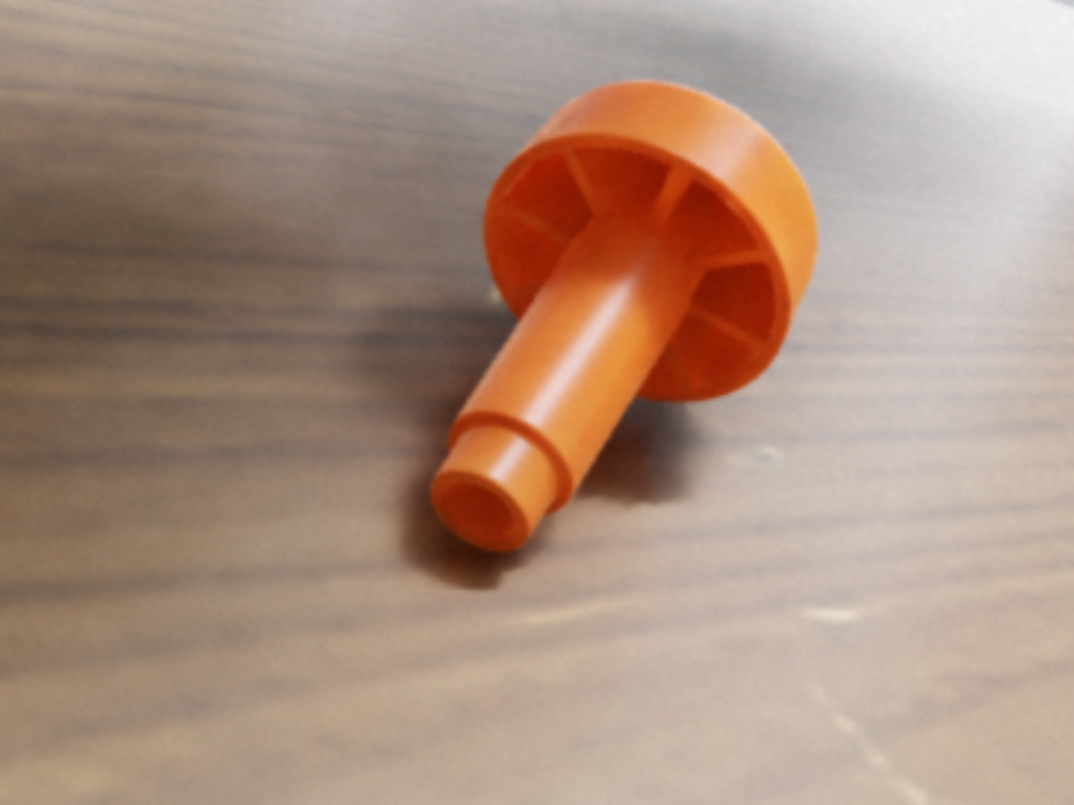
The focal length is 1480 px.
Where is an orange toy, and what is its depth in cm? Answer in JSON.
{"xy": [715, 234], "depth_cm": 14.9}
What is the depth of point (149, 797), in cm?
9.4
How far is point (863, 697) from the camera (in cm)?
13.3
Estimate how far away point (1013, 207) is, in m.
0.288
